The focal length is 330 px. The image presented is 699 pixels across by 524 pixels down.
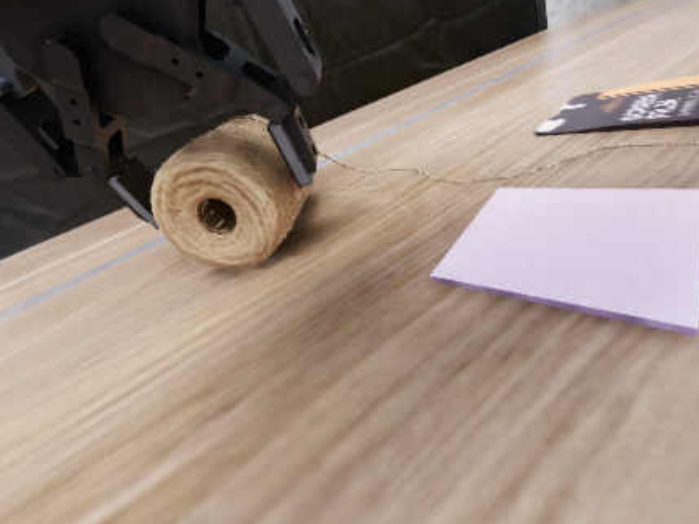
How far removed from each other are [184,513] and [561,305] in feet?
0.391

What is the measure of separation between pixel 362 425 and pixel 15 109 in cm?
19.8

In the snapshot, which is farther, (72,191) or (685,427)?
(72,191)

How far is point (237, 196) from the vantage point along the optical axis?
0.553ft

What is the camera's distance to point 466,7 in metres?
0.716

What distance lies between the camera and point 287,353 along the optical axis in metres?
0.125

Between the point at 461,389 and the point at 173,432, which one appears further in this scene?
the point at 173,432

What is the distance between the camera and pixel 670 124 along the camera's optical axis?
0.171 meters

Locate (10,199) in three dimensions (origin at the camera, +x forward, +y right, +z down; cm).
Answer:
(46.3, -44.5, -8.3)

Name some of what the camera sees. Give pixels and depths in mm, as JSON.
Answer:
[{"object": "purple sticky note", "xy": [652, 254], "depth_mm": 101}, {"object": "brown twine", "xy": [217, 227], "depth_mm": 181}]

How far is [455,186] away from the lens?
0.200 metres

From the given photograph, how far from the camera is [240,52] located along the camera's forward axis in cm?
15.2

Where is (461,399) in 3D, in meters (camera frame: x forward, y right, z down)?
(0.088, 0.030, 0.037)

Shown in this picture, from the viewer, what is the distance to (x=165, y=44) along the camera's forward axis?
12.7 centimetres

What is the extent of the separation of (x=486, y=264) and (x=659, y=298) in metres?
0.050

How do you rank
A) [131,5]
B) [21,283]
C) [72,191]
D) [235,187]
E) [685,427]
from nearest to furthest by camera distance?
[685,427] → [131,5] → [235,187] → [21,283] → [72,191]

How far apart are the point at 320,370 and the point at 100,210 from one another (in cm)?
54.8

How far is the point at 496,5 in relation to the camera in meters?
0.759
